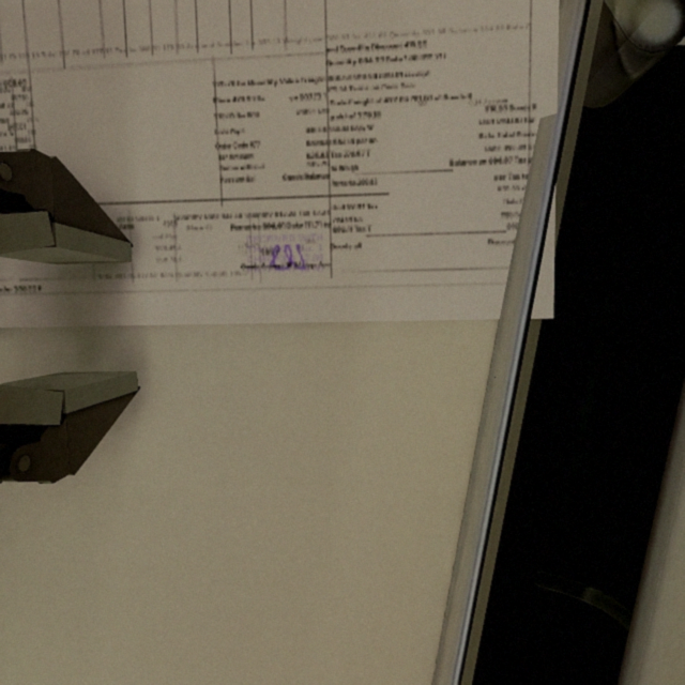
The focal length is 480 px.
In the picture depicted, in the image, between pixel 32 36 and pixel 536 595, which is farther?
pixel 536 595

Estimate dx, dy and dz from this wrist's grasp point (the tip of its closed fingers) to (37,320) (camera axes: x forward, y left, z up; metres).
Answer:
(0.010, 0.025, 0.000)

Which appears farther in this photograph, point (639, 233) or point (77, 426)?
point (639, 233)

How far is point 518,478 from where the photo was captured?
1.047ft

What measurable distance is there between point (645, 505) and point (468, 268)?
0.845 ft

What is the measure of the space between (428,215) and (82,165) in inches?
4.59

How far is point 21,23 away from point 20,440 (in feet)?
0.454

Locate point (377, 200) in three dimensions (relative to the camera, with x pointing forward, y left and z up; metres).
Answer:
(0.157, -0.011, 0.046)

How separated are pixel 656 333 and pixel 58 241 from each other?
1.076ft

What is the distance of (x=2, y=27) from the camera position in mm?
160

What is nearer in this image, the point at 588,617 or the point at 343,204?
the point at 343,204

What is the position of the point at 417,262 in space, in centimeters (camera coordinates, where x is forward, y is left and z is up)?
(15.7, -2.5, 2.6)

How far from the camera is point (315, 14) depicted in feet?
0.501

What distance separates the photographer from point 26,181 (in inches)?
4.33

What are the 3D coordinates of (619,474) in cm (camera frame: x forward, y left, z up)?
(31.4, -18.0, -8.6)

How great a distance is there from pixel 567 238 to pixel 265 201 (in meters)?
0.224

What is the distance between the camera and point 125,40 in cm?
15.8

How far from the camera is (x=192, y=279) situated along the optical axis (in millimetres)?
163

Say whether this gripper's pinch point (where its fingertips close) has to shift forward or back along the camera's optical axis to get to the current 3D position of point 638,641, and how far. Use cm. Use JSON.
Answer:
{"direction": "back", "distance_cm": 4.0}

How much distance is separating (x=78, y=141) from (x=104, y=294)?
5.1 cm

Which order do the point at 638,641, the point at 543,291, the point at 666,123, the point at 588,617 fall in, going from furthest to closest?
the point at 588,617, the point at 666,123, the point at 543,291, the point at 638,641

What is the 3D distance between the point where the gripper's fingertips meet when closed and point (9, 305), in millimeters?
37

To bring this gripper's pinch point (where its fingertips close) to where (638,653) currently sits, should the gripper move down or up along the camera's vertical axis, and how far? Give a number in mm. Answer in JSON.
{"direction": "down", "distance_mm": 83}

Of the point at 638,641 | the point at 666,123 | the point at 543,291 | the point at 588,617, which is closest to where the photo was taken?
the point at 638,641

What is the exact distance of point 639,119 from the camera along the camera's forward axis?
0.298m

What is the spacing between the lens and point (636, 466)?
1.026 ft

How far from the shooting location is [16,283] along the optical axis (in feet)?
0.549
